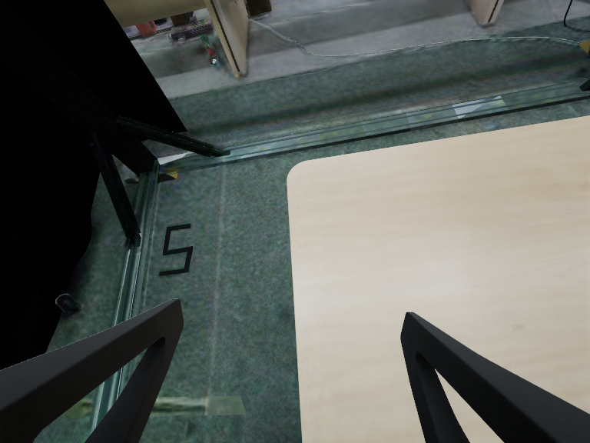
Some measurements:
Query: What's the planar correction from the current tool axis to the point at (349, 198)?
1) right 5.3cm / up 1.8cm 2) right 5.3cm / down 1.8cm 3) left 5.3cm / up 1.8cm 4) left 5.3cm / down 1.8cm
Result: 2) right 5.3cm / down 1.8cm
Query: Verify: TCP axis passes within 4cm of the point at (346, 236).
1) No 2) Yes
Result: 1) No
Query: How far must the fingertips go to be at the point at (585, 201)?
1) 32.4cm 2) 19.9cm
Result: 1) 32.4cm
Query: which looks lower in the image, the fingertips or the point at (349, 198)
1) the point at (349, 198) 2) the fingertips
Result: 2) the fingertips
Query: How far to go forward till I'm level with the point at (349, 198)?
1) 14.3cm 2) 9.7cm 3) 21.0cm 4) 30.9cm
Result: 3) 21.0cm
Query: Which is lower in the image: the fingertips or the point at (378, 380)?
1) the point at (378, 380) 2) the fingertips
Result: 1) the point at (378, 380)
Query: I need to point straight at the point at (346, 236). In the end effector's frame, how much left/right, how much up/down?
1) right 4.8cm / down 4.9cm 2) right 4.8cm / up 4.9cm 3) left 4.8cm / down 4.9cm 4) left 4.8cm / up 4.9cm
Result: 1) right 4.8cm / down 4.9cm
